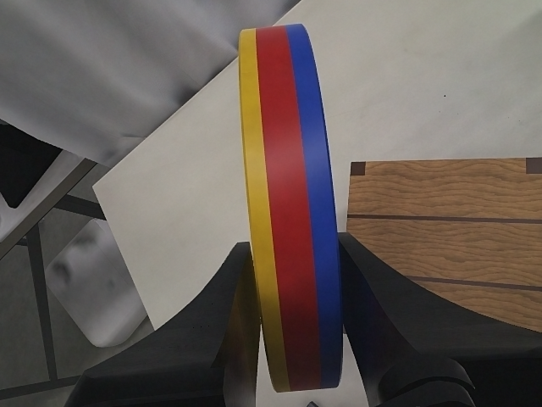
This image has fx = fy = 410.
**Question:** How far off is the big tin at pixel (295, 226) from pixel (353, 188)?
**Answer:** 24.3 centimeters

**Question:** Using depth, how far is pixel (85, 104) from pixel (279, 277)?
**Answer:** 44.8 centimeters

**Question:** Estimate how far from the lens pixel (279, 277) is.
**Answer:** 9.7 centimeters

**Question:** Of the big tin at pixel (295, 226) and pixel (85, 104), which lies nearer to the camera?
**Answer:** the big tin at pixel (295, 226)

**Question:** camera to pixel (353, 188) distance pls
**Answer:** 32.9 centimeters

